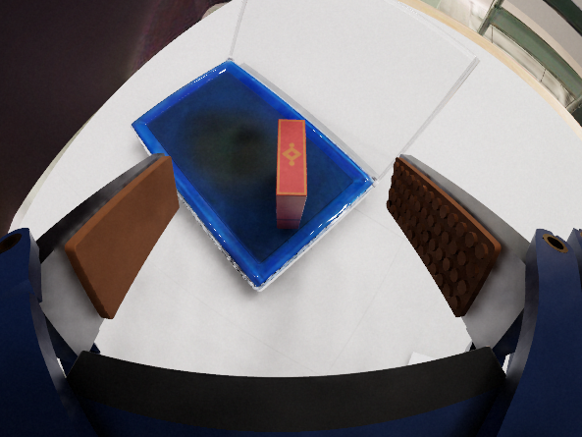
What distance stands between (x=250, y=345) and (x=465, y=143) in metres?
0.208

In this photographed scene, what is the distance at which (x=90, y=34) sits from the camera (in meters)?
0.586

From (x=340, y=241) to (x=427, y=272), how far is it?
0.058 m

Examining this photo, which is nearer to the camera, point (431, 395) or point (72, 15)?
point (431, 395)

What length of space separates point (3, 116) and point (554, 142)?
132.8 centimetres

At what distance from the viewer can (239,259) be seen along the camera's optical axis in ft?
0.399

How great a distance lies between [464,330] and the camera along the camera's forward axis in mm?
132

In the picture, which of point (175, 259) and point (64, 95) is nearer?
point (175, 259)

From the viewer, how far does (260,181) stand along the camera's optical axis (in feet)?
0.444

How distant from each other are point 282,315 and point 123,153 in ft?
0.498

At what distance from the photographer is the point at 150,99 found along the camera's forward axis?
6.79 inches

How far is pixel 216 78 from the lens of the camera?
15.8 cm

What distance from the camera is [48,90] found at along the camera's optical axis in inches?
22.87

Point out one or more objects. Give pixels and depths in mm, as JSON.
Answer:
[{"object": "small red box", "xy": [285, 182], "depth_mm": 88}]

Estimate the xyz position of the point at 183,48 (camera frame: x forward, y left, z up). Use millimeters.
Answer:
(192, 96, 155)

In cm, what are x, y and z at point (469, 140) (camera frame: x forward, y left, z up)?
(17.4, -14.5, 6.3)

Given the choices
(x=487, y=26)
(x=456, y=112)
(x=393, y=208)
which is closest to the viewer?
(x=393, y=208)

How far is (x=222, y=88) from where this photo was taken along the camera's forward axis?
15.4cm
